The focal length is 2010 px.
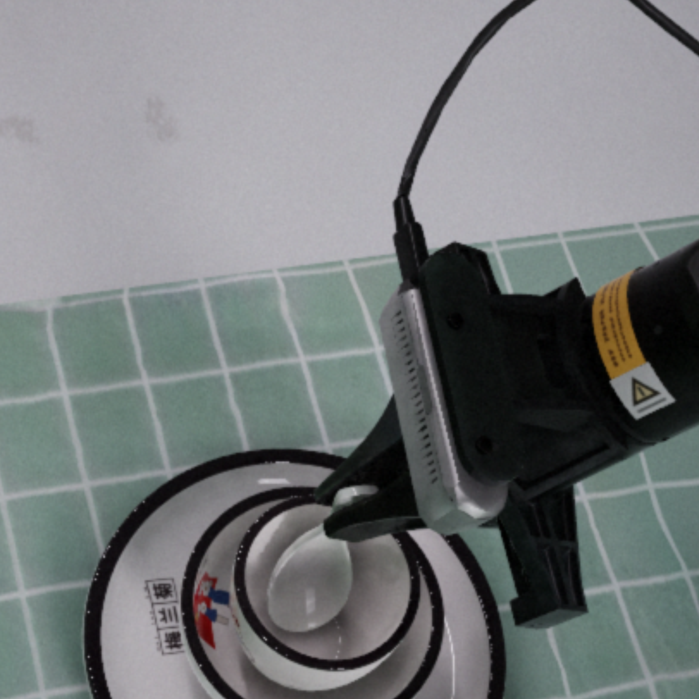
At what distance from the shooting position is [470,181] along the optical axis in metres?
1.044

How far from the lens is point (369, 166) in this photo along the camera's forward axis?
1.036 m

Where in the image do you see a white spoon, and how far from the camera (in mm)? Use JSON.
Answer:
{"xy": [296, 581], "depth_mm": 861}

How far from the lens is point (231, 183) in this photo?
101.3 cm

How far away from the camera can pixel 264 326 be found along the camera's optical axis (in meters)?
0.975

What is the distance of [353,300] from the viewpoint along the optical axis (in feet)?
3.259

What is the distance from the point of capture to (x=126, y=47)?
1041mm

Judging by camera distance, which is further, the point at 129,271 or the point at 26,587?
the point at 129,271

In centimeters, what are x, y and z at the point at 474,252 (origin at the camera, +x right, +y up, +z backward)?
(4.7, 3.7, -75.8)

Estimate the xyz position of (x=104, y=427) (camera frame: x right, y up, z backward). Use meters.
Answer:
(-0.113, -0.036, -0.930)

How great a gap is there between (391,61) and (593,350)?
42.5 centimetres

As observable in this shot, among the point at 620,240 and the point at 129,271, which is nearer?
the point at 129,271

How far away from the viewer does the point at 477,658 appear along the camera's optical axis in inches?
35.29

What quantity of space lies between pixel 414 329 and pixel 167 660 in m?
0.276

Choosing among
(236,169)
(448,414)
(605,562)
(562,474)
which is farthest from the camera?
(236,169)

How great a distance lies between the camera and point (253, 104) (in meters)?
1.040

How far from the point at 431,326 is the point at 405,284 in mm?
22

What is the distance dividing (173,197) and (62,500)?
17.6 cm
